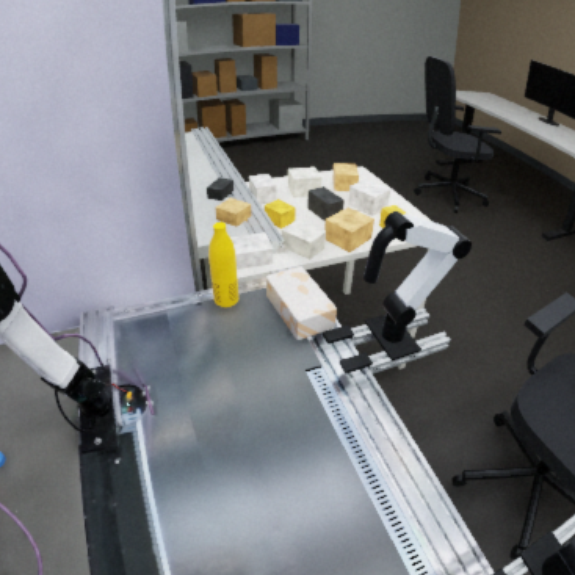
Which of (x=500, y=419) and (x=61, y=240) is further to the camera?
(x=500, y=419)

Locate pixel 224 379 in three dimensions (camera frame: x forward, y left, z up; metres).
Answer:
(0.831, 0.127, -0.189)

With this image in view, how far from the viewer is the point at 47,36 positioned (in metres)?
0.58

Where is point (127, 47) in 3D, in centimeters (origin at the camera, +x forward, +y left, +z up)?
(65.5, 29.8, 45.1)

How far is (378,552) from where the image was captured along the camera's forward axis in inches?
21.96

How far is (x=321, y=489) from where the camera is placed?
0.65 m

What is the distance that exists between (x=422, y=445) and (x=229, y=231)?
1101 millimetres

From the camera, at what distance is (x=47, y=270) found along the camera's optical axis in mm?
870

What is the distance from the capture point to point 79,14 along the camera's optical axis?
0.58 m

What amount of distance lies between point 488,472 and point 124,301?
4.405 ft

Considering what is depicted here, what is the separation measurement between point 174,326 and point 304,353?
1.014 feet

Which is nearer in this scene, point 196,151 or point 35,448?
point 35,448

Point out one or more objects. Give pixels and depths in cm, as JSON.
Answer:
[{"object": "yellow bottle", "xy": [220, 267], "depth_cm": 91.9}, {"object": "white marbled block", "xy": [295, 237], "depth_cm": 123.1}]

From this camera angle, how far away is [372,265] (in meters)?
0.75

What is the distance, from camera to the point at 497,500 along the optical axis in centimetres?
130.3

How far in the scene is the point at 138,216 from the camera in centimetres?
88.2

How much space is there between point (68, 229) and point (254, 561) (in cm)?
76.0
